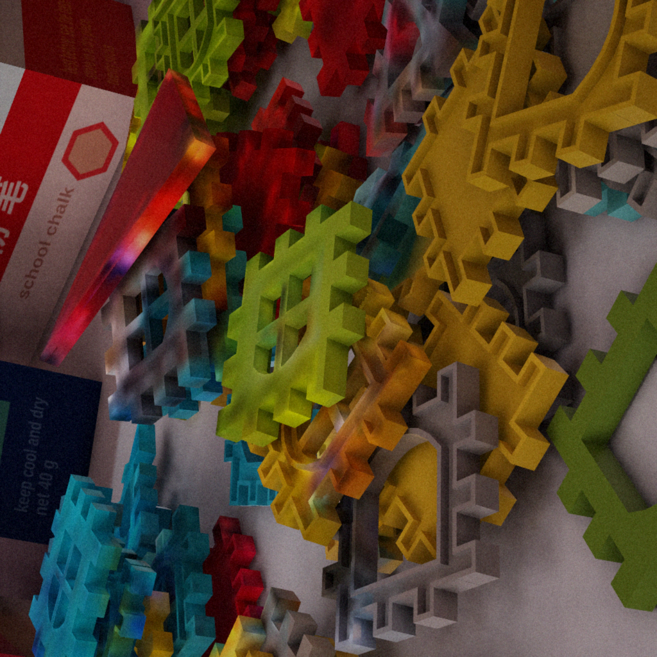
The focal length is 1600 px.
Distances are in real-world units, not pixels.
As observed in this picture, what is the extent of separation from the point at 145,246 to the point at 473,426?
14.2 cm

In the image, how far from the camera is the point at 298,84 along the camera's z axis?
46.1 cm

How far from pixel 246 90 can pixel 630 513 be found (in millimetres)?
269

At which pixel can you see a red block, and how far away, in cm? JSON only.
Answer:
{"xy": [122, 237], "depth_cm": 41.6}

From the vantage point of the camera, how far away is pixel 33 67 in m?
0.632

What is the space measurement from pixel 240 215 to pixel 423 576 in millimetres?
137

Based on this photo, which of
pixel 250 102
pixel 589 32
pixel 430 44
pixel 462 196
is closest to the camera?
pixel 589 32

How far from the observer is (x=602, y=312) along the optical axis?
31.4 cm

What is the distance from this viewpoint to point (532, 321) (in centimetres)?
32.5

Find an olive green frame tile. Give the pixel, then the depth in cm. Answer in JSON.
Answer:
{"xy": [631, 535], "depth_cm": 28.0}

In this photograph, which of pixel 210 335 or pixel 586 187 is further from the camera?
pixel 210 335

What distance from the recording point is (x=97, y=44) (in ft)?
2.188

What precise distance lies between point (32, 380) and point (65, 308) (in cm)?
18.0

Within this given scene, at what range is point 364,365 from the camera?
1.114 feet

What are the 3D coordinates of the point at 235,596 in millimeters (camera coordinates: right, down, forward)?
(-26, 75, 445)

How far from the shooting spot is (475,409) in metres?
0.319

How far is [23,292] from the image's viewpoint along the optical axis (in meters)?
0.710

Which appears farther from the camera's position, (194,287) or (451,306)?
(194,287)

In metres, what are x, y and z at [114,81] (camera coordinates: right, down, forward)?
(-0.087, -0.101, 0.650)
